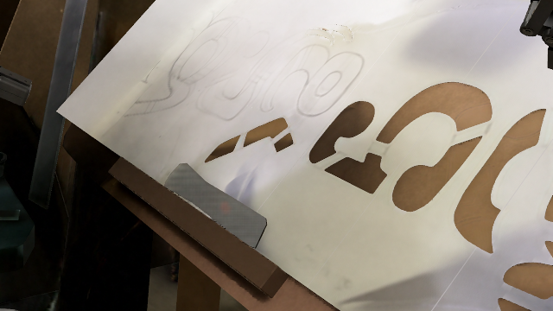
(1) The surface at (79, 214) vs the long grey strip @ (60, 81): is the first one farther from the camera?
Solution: Yes
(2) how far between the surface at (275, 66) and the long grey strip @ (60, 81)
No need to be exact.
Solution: 40 centimetres
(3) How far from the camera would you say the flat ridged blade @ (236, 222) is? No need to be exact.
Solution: 60 centimetres
